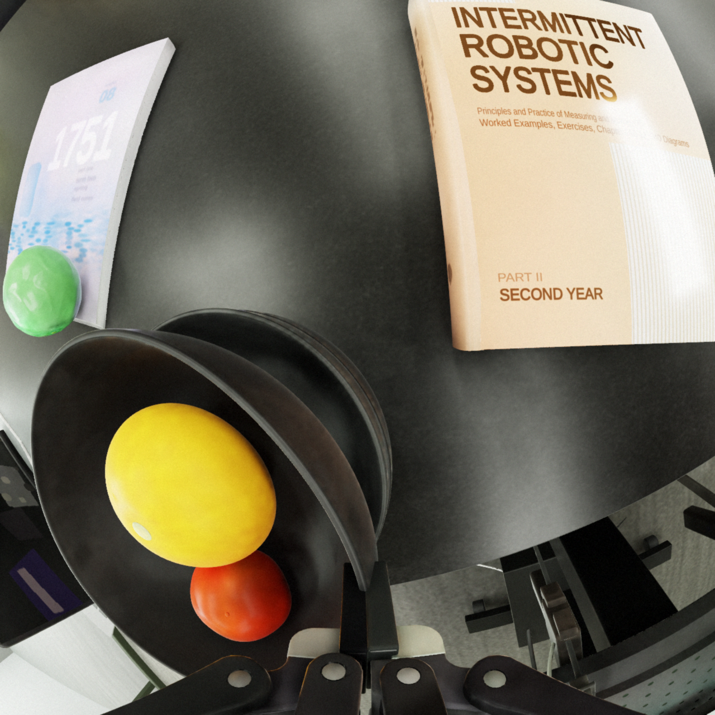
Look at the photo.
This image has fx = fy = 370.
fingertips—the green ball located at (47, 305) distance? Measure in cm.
29.0 cm
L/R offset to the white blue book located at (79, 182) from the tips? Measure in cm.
left: 26.8 cm
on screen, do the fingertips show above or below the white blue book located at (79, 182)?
below
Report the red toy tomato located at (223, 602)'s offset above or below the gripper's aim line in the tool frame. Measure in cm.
down: 3.2 cm
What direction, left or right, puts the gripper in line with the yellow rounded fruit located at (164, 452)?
left
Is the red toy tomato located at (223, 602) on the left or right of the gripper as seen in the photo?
left
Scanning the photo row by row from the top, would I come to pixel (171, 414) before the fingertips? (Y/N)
Y
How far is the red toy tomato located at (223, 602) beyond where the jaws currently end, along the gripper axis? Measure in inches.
0.7 in
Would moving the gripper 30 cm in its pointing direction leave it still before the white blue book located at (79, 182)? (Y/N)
N
